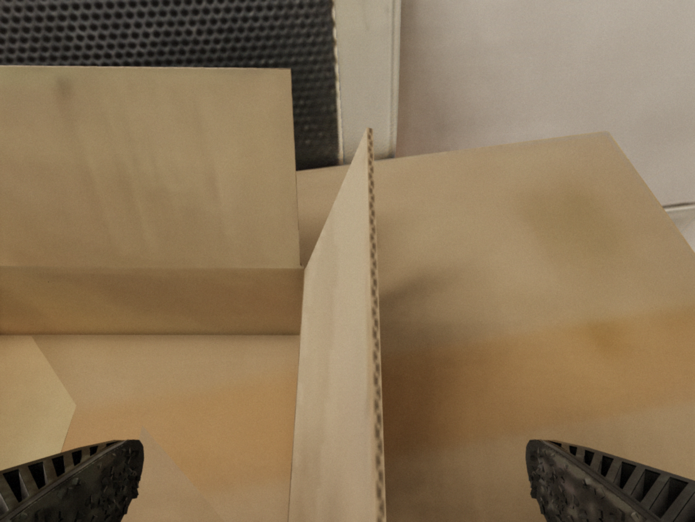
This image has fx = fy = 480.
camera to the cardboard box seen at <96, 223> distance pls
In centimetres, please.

Looks like 23.2 centimeters.

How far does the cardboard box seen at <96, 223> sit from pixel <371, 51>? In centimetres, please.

I'd say 22.9 centimeters.

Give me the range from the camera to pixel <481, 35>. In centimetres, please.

About 48.9 centimeters from the camera.

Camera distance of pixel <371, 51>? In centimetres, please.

35.2 centimeters, roughly.

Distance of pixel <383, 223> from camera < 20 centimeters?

No

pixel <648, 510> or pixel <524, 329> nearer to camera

The closer one is pixel <648, 510>.

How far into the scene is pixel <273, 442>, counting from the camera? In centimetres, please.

27.7 centimeters or so.

